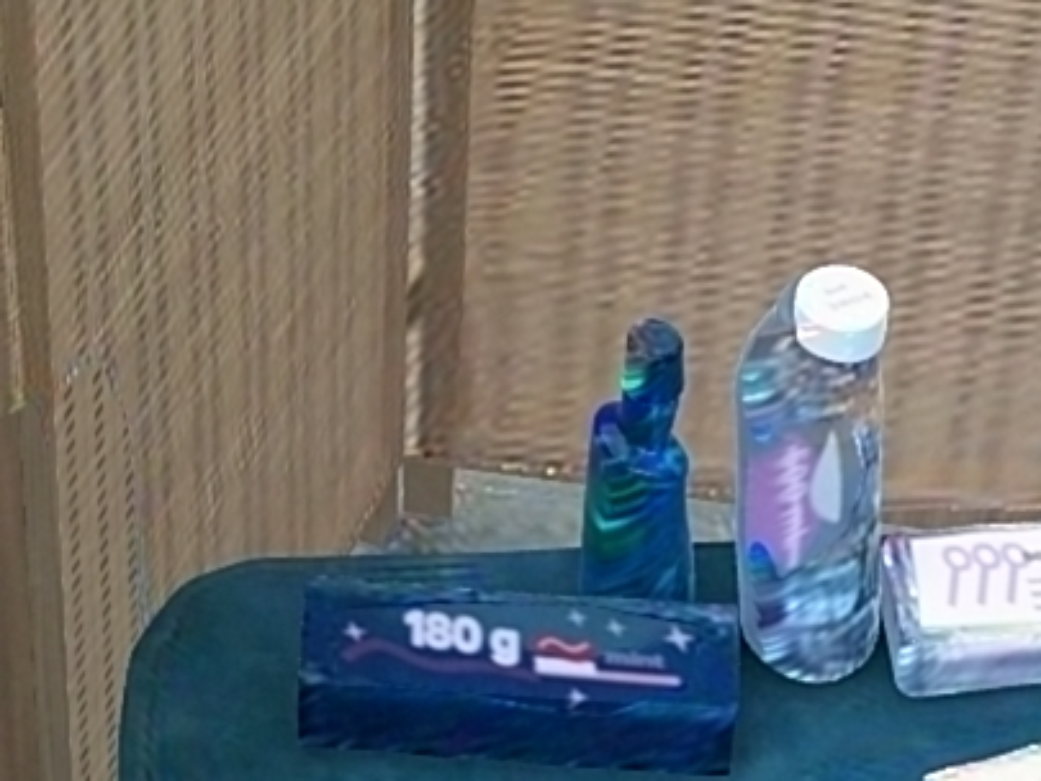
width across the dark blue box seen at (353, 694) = 0.06 m.
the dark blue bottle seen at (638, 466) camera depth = 1.38 m.
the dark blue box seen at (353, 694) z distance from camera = 1.37 m.
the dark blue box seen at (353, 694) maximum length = 0.16 m.
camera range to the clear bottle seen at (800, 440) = 1.35 m.
